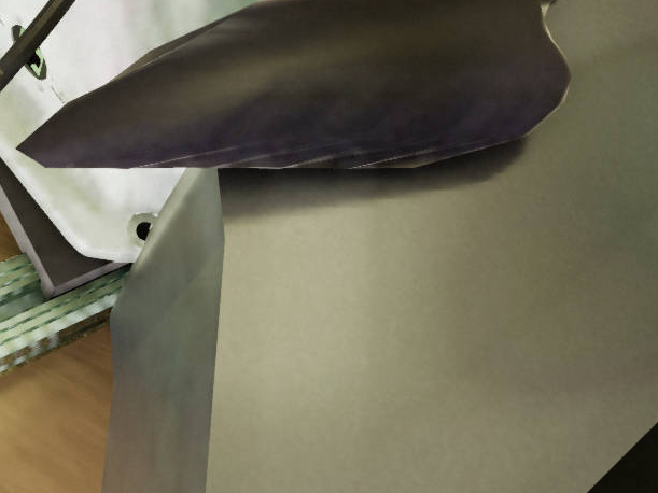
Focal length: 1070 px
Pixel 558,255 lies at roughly 33.9 cm from the camera.
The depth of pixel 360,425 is 29.2 cm.
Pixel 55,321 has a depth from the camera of 43.5 cm.
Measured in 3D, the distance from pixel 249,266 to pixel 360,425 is 5.4 cm.
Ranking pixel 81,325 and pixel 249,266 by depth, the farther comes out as pixel 81,325.
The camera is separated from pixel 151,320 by 37.6 cm.
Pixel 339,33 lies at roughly 29.3 cm from the camera.
